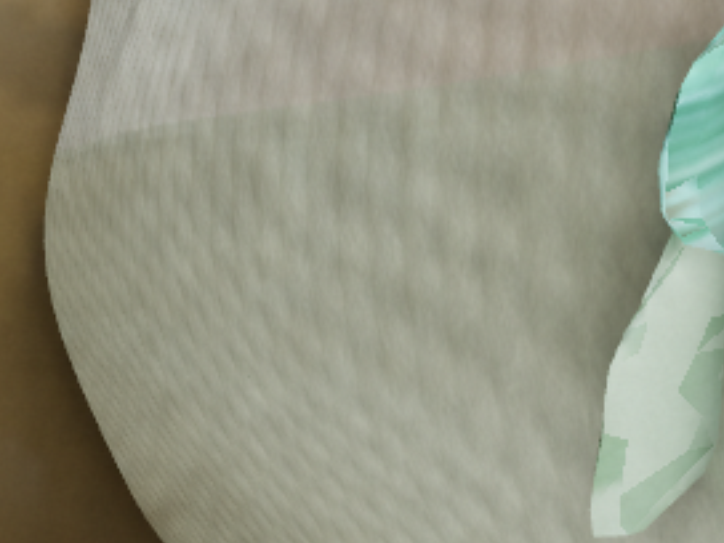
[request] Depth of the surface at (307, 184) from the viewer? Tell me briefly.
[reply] Close to 16.6 cm.
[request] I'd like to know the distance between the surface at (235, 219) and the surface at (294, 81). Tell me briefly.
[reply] Close to 3.1 cm.
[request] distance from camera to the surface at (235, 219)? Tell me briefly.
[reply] Looks like 18.7 cm.
